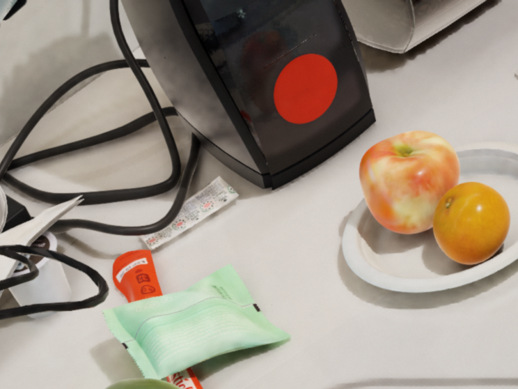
narrower than 0.1 feet, the orange at [469, 217]?

No

Camera-to-apple at [428, 164] range? No need to be exact. Answer in a sentence.

Along the camera's viewing axis, the apple at [428, 164] is 5 feet out.

